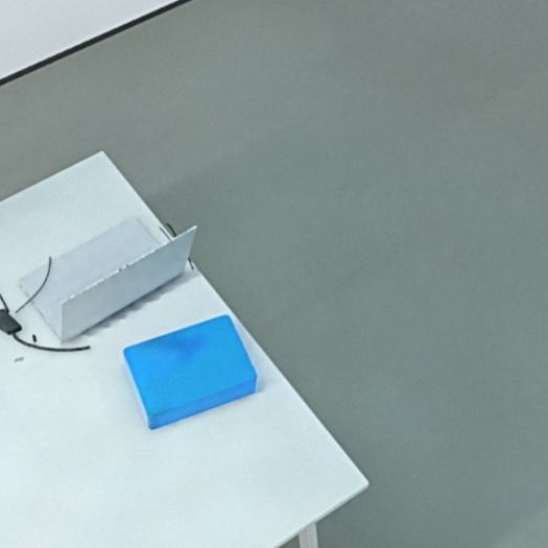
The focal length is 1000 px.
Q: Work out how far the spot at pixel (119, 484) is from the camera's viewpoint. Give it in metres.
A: around 2.28m
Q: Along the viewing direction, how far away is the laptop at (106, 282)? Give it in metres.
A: around 2.31m
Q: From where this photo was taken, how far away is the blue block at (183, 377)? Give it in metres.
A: around 2.36m
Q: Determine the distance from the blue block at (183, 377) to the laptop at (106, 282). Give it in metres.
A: around 0.29m
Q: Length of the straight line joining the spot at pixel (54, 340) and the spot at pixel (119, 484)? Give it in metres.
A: around 0.43m
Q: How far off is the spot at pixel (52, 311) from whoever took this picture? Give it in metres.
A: around 2.53m
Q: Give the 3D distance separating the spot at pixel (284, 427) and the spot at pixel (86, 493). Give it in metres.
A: around 0.49m
